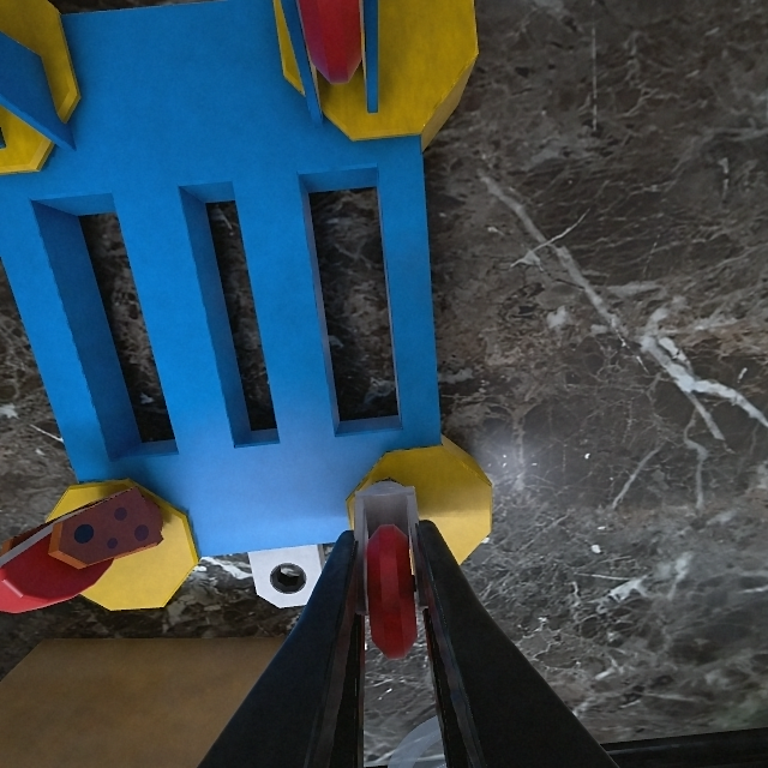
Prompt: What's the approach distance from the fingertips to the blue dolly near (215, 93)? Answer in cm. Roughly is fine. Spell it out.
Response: Six centimetres.

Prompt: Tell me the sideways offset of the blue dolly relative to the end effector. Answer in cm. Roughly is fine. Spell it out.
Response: Five centimetres to the left.

